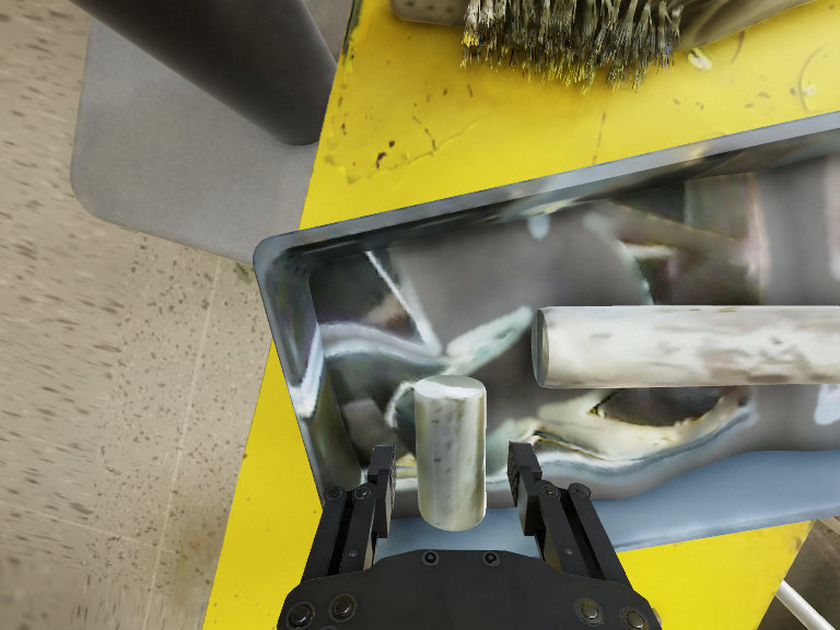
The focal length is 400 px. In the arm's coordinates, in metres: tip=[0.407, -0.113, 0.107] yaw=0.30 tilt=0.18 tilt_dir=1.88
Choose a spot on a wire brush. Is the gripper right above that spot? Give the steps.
Wire brush: pixel (622, 27)
Spot straight below the gripper: (449, 436)
Error right in the picture ≈ 0.084 m
Error up in the picture ≈ 0.181 m
Picture right, in the arm's axes = (cos(yaw), sin(yaw)) = (cos(0.30), sin(0.30)) = (0.955, 0.296)
Picture up, in the arm's axes = (-sin(yaw), cos(yaw)) = (-0.296, 0.955)
Move = error right × picture right + error up × picture up = 0.084 × (0.955, 0.296) + 0.181 × (-0.296, 0.955) = (0.027, 0.198) m
New position = tip + move = (0.407, -0.113) + (0.027, 0.198) = (0.434, 0.085) m
Distance to move = √(0.027² + 0.198²) = 0.200 m
Lined up (within 0.02 m)? 0.200 ≥ 0.02, so no
